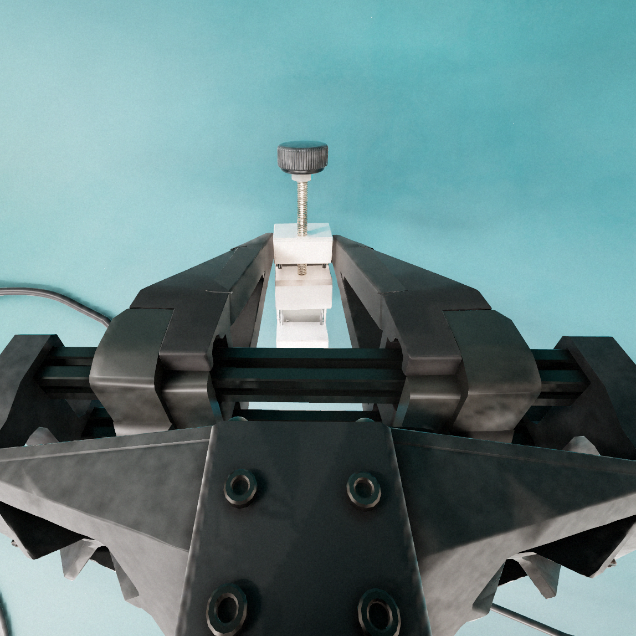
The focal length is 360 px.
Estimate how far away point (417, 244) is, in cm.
20.4
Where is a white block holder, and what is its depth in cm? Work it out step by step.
Pixel: (304, 265)
Opposite edges: (273, 244), (332, 244)
Apparent span = 332 - 273 = 59 px
True span: about 2.5 cm
Depth = focal length * true span / apparent span = 360 * 2.5 / 59 = 15.3 cm
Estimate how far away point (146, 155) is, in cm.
22.2
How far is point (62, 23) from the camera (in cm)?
22.1
